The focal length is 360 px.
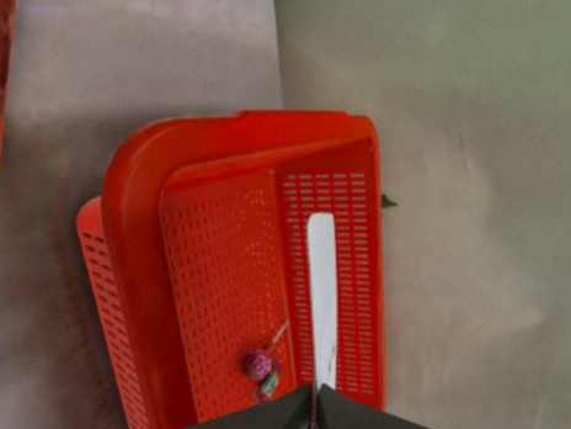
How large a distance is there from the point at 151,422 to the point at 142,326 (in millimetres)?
42

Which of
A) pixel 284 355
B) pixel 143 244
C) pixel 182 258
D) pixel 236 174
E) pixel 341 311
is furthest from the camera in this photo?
pixel 284 355

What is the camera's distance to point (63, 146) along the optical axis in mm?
215

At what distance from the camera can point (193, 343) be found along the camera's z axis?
0.963 ft

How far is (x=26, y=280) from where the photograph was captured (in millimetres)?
202

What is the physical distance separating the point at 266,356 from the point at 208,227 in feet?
0.438

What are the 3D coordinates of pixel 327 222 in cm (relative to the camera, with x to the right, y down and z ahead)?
(2.4, 0.4, 19.3)

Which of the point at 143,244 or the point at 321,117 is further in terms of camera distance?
the point at 321,117

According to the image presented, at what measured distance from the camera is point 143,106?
254 mm

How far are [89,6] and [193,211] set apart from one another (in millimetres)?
138

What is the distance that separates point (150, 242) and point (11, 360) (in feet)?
0.414

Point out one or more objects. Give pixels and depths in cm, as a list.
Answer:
- white pouch [323, 244]: 17.3 cm
- red plastic basket [199, 153]: 15.4 cm
- pink lollipop [256, 370]: 32.7 cm

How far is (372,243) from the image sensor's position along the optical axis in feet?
1.149

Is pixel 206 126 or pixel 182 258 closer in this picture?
pixel 206 126

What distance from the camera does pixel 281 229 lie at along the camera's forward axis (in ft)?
1.252

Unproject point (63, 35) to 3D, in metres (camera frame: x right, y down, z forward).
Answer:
(-0.117, -0.095, 0.213)

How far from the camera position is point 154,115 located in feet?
0.857

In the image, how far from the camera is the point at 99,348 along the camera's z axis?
235 millimetres
